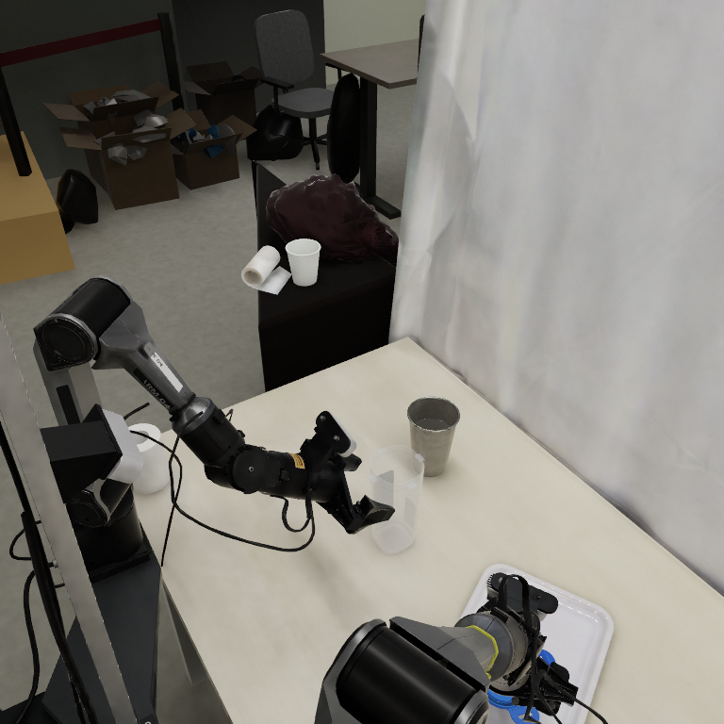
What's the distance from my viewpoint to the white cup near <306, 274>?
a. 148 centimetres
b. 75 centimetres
a

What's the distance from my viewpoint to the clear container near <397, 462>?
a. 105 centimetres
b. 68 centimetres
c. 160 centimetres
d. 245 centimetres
a

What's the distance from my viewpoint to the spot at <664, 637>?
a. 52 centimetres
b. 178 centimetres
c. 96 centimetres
c

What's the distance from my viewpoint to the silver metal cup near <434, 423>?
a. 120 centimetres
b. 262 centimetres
a

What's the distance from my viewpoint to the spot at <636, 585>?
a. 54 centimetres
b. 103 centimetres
b

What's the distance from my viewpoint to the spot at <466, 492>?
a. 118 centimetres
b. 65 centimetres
a

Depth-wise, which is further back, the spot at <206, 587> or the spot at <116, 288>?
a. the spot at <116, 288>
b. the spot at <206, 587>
b

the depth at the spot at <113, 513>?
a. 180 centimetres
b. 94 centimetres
b

